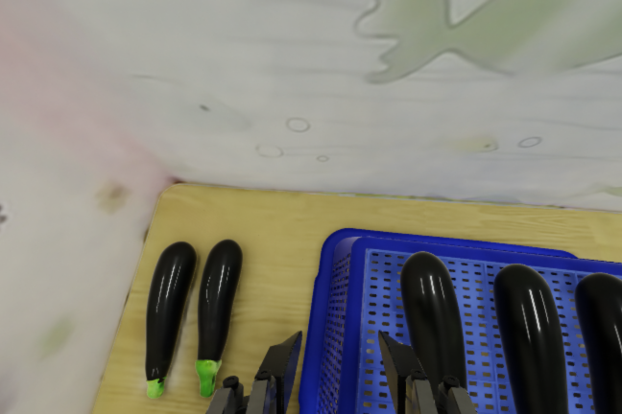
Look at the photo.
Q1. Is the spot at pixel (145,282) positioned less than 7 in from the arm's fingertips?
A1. no

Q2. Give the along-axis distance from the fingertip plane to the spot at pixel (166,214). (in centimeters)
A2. 18.4 cm

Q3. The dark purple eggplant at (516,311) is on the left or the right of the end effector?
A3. right

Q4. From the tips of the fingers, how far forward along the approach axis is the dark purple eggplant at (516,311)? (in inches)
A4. 0.7 in

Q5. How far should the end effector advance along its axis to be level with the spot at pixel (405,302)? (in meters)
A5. 0.025 m

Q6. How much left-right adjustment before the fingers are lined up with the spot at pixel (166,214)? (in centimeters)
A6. left by 23.7 cm

